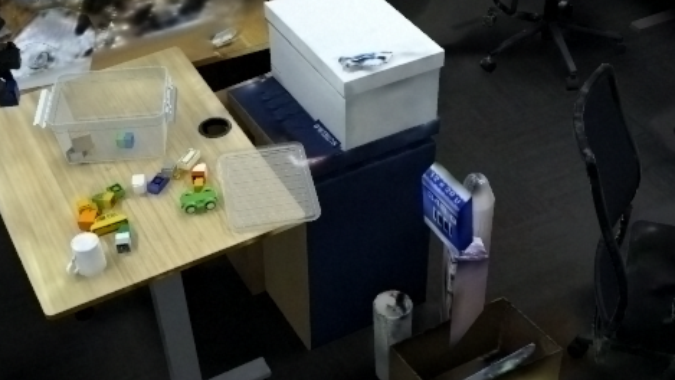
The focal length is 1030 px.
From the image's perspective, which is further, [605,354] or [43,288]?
[605,354]

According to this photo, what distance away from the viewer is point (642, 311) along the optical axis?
9.291 feet

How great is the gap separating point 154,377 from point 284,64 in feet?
3.587

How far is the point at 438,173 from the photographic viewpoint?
2884mm

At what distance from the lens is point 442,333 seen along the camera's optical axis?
10.370ft

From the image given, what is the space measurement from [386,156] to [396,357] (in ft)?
1.968

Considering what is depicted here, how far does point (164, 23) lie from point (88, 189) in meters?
0.988

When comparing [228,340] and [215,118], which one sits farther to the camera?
[228,340]

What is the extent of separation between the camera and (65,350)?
3.420 metres

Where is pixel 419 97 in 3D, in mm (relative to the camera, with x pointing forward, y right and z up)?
(2970, 236, 267)

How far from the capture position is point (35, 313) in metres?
3.553

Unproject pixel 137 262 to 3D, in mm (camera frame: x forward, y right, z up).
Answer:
(2514, -489, -178)

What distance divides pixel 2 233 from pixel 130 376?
909 millimetres

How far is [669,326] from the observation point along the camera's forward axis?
2.789 metres

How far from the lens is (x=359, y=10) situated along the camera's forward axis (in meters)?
3.079

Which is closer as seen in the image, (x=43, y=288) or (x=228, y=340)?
(x=43, y=288)

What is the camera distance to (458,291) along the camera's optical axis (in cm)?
304.0
